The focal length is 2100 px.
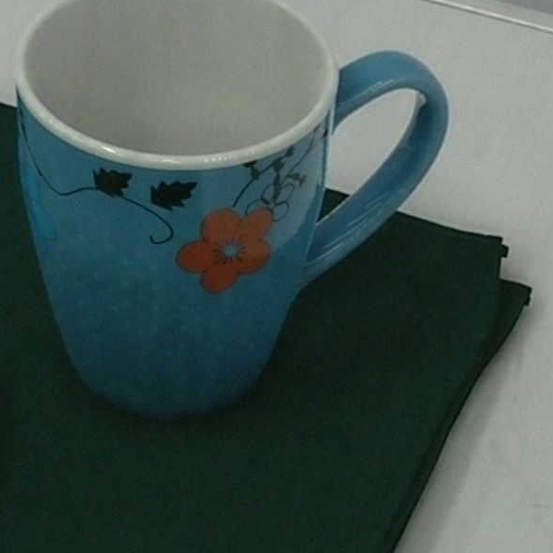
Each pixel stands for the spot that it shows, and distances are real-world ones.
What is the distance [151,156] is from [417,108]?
10.7 centimetres

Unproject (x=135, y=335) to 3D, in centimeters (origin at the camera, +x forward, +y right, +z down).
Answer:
(54.9, -3.7, 1.5)

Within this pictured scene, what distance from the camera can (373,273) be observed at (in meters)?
0.630

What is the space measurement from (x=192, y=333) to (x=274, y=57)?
79mm

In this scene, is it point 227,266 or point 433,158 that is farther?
point 433,158

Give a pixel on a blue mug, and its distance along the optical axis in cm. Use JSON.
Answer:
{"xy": [196, 201], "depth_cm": 51.3}

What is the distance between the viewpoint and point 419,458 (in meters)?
0.558

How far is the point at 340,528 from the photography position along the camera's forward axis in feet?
1.774

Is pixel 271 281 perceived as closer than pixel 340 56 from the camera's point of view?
Yes

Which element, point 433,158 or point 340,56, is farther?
point 340,56

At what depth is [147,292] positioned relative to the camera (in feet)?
1.753

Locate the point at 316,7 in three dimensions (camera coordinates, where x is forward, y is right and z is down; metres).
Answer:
(0.749, 0.014, -0.096)

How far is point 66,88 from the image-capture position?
568mm

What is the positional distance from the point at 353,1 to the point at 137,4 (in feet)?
0.655

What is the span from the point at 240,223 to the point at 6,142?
0.557 ft

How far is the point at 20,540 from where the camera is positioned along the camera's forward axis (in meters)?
0.548

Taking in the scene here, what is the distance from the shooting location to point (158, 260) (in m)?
0.525

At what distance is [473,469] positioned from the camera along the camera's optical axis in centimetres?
58.3
